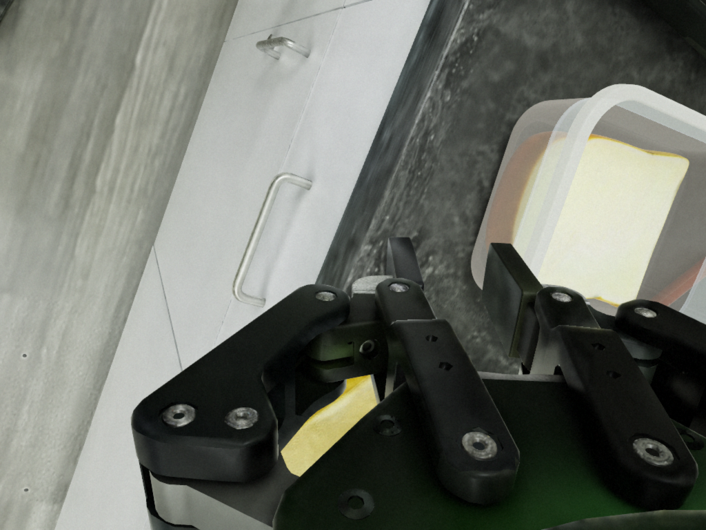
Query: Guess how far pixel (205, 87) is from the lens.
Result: 1016 mm
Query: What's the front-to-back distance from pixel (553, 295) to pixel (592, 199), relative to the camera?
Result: 178 mm
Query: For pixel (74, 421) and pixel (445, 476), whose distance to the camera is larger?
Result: Pixel (74, 421)
